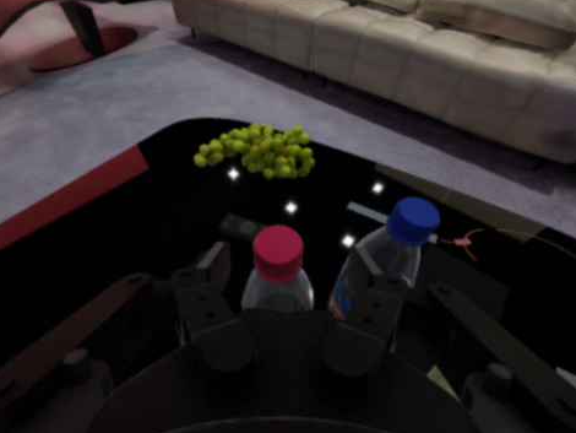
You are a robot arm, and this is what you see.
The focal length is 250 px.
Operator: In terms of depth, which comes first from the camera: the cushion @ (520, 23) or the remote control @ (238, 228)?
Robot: The remote control, I think.
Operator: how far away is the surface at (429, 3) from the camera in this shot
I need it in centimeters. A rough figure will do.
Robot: I'd estimate 133 centimeters.
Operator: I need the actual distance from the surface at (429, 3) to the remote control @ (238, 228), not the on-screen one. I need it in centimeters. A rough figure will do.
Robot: Just about 167 centimeters.
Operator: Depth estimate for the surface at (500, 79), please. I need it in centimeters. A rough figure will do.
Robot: The camera is 105 centimeters from the surface at (500, 79).
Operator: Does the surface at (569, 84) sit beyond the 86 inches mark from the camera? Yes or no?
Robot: no
